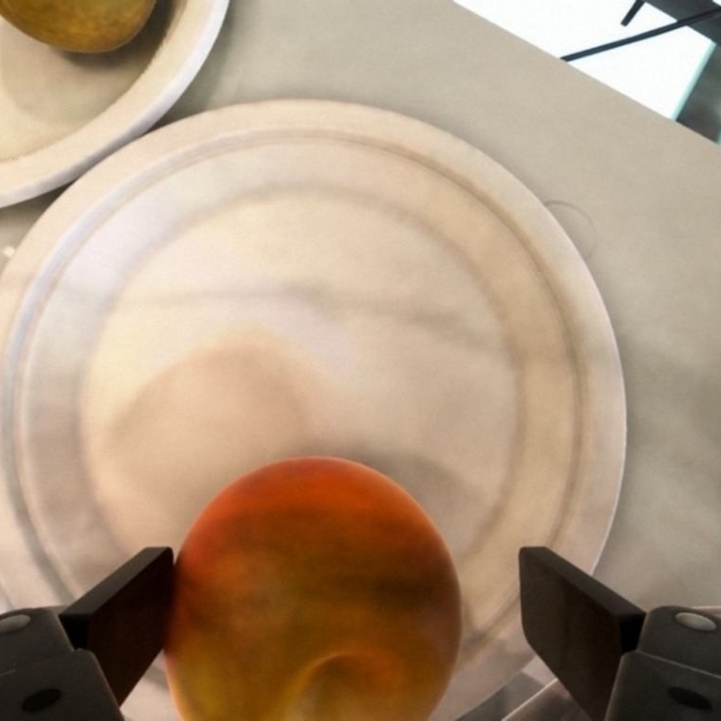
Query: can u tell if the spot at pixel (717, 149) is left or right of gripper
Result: Right for the spot at pixel (717, 149).
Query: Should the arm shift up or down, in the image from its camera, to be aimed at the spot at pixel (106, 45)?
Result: The answer is up.
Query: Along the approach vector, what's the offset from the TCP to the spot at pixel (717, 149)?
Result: Approx. 45 mm.
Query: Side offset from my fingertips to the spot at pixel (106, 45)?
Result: For the spot at pixel (106, 45): 90 mm left.
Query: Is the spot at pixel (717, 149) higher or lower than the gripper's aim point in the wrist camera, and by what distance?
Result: Looks like 154 mm up.
